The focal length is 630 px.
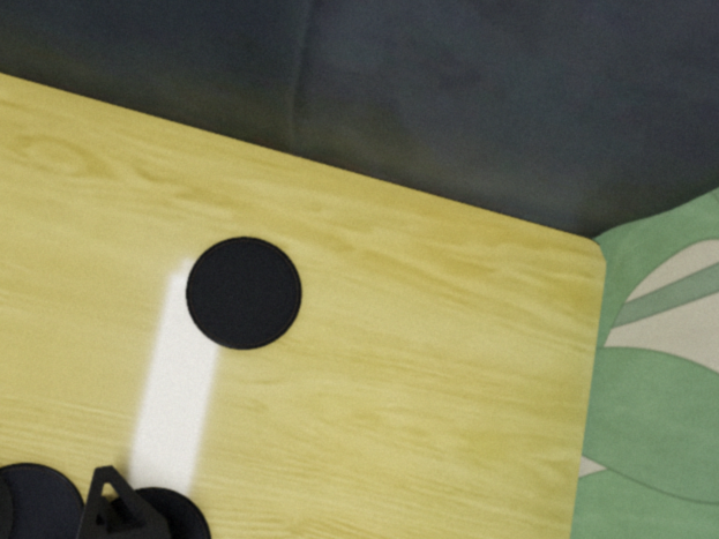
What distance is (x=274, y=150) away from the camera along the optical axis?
663 millimetres

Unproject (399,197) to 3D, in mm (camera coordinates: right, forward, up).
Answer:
(44, 678, 77)

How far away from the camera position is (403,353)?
646mm

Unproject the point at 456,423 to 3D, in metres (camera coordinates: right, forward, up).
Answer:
(0.100, 0.642, -0.158)

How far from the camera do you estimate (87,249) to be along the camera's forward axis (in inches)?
23.95

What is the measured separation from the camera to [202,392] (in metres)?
0.602

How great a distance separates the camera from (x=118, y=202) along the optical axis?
0.623 m

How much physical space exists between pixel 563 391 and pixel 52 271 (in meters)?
0.535

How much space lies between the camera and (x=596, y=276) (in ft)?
2.308

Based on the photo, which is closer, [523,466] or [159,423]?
[159,423]

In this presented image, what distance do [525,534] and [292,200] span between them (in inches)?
16.46

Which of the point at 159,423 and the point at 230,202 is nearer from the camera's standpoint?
the point at 159,423

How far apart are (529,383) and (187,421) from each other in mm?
353

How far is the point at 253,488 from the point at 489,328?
0.957 ft

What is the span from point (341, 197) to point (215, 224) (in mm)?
134

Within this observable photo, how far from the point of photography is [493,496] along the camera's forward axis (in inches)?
24.99

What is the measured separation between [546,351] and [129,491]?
0.434 m

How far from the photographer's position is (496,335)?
0.669 meters

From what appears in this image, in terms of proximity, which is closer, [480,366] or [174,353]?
[174,353]

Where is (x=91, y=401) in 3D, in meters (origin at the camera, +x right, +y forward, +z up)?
(-0.251, 0.583, -0.123)

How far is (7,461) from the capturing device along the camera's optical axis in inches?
22.06
